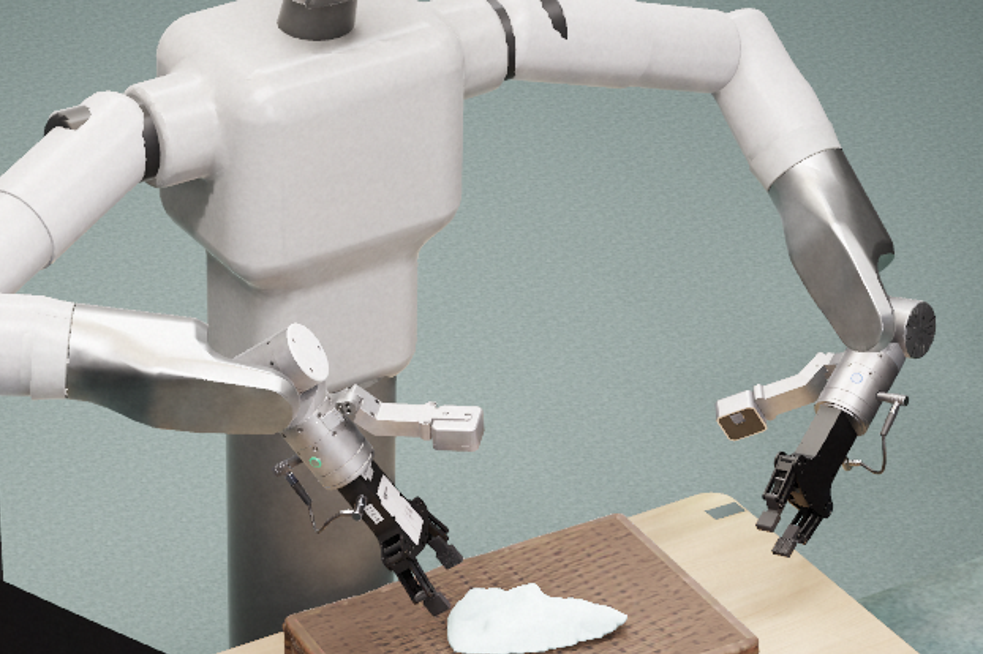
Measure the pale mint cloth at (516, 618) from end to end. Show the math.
True size ≈ 15.6 cm
Edges: (447, 626), (612, 609)
Apparent size = √((612 - 447)² + (626 - 609)²) = 166 px
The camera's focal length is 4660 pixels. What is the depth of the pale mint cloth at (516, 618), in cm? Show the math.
Depth = focal length × true size / apparent size = 4660 × 15.6 / 166 = 437.9 cm
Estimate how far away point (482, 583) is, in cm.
444.5
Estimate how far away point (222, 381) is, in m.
4.090
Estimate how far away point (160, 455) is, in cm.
599.7
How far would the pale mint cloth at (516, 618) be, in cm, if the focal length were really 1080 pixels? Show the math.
Depth = focal length × true size / apparent size = 1080 × 15.6 / 166 = 101.5 cm
